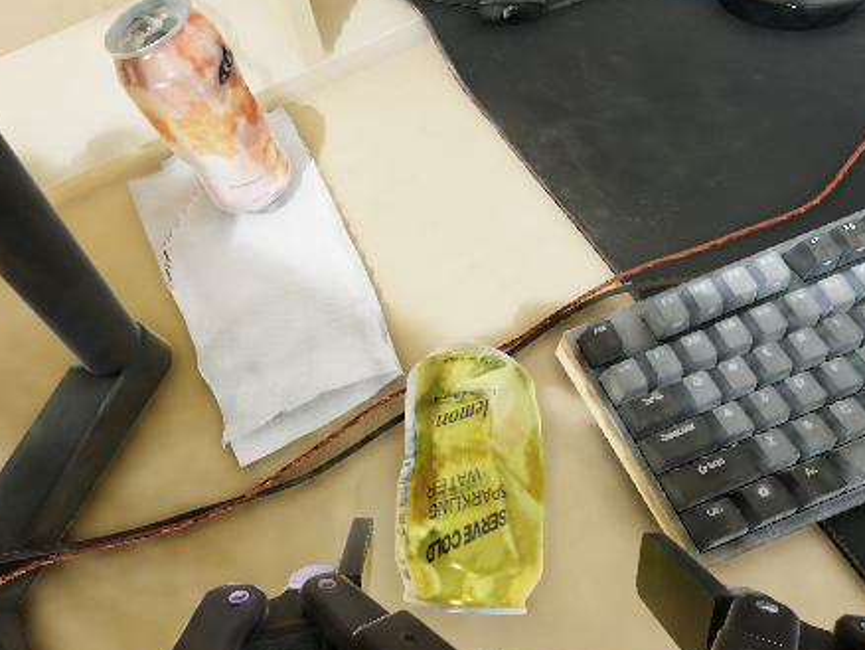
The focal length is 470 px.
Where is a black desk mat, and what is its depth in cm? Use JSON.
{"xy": [654, 172], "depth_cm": 32.9}
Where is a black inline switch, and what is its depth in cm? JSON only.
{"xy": [508, 8], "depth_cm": 39.7}
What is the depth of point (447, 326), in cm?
30.7
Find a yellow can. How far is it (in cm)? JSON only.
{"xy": [490, 514], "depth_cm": 19.4}
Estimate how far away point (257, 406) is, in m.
0.289
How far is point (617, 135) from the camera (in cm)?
34.8
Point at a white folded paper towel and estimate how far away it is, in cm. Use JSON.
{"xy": [314, 317], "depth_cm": 30.9}
